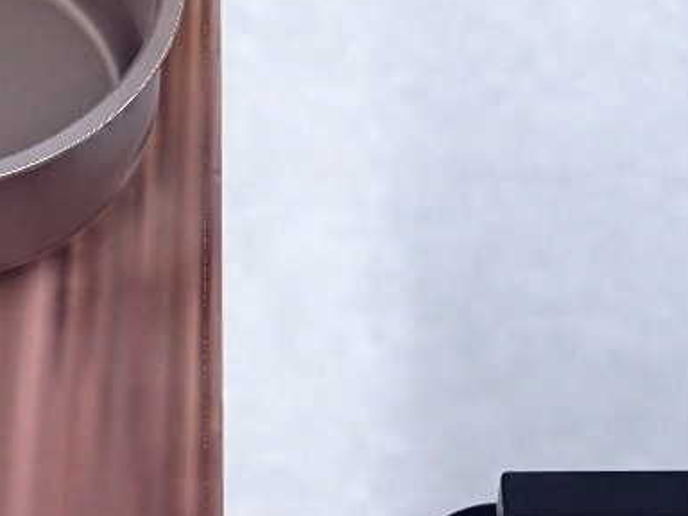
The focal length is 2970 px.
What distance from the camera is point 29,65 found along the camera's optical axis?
75.3 cm

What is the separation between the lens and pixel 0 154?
737 mm

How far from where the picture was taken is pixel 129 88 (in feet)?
2.241

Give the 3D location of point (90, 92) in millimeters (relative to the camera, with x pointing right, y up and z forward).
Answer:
(-64, 42, 749)

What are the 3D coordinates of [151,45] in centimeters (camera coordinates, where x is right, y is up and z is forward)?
(-4.5, 4.9, 69.1)

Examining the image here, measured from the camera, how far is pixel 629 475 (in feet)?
4.838

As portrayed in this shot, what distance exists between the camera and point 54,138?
0.675 meters

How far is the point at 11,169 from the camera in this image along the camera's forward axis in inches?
26.31

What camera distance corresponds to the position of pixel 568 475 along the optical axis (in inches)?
58.01

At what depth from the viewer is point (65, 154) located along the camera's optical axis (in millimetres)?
684

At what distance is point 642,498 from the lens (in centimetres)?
146.7
